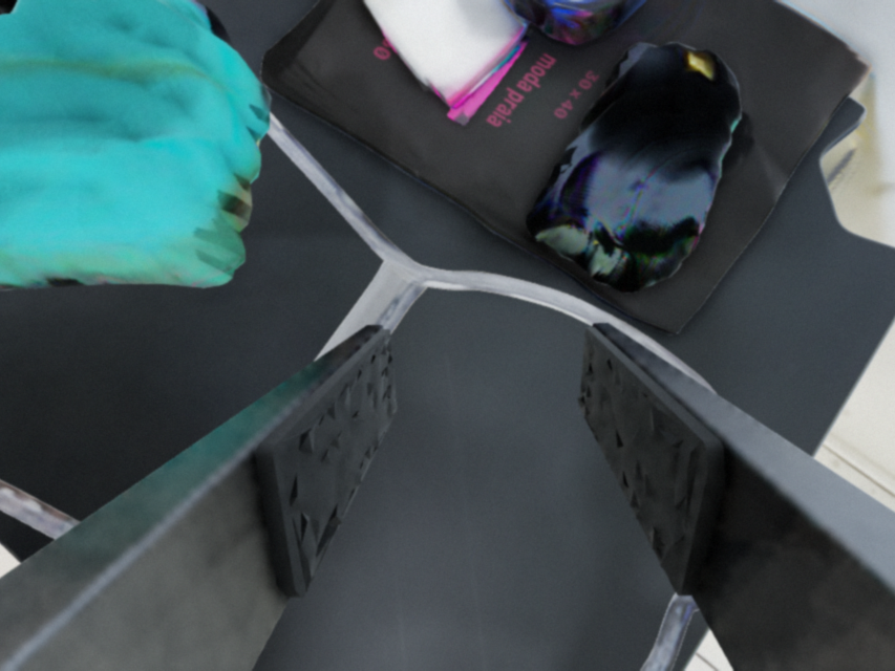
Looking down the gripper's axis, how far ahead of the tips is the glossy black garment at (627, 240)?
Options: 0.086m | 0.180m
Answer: 0.180m
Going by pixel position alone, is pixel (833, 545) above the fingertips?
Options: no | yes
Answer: no
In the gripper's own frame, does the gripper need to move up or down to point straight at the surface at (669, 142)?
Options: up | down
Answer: up
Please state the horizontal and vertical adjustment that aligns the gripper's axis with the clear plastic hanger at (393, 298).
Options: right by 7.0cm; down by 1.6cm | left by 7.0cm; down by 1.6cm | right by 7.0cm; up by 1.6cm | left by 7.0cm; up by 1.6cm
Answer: left by 7.0cm; down by 1.6cm
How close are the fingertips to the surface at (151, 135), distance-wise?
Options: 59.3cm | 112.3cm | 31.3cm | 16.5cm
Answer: 16.5cm
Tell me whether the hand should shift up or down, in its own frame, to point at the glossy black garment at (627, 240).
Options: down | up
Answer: up
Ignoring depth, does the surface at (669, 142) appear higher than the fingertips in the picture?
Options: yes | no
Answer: yes
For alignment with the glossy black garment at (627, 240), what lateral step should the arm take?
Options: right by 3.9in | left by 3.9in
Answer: right by 3.9in
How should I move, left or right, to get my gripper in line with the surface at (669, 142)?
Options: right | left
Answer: right
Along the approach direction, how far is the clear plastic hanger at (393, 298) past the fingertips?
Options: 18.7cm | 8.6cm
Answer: 18.7cm
